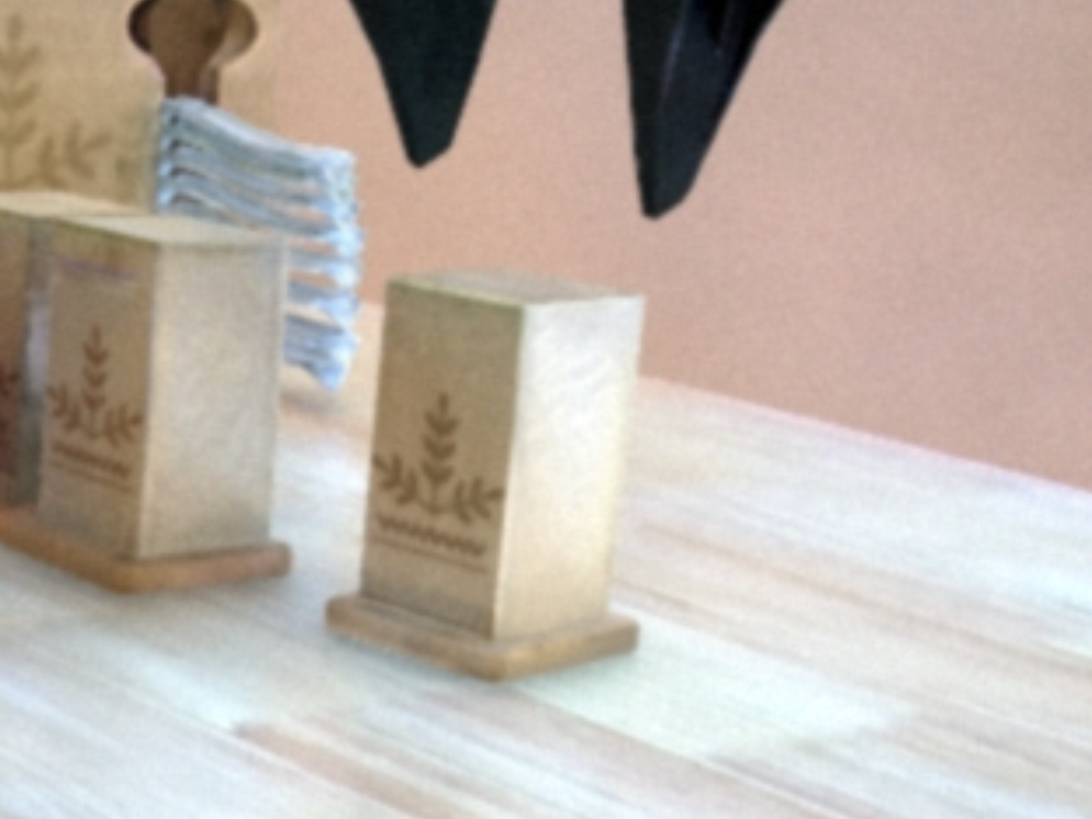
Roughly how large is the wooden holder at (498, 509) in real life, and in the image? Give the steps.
True size: about 8.6 cm
Edges: (483, 639), (517, 269)
Apparent size = sqrt((517 - 483)^2 + (639 - 269)^2) = 372 px
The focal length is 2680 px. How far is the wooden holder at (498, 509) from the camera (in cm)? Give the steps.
Distance from the camera = focal length * true size / apparent size = 2680 * 8.6 / 372 = 62.0 cm
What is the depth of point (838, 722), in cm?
59.6
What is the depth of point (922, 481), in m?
0.860
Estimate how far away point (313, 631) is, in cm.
63.6
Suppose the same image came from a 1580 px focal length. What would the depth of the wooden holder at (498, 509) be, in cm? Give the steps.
Distance from the camera = focal length * true size / apparent size = 1580 * 8.6 / 372 = 36.5 cm
